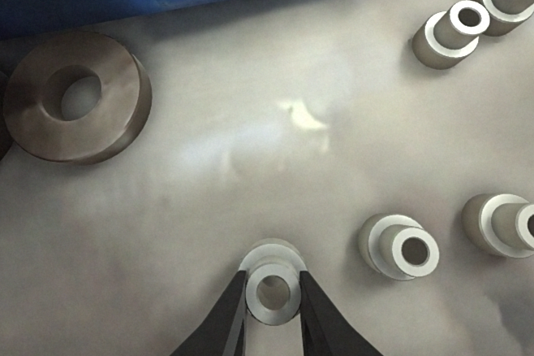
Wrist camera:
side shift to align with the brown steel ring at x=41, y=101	left 12.1 centimetres
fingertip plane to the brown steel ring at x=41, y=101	5.9 centimetres
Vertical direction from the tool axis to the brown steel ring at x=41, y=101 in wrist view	up
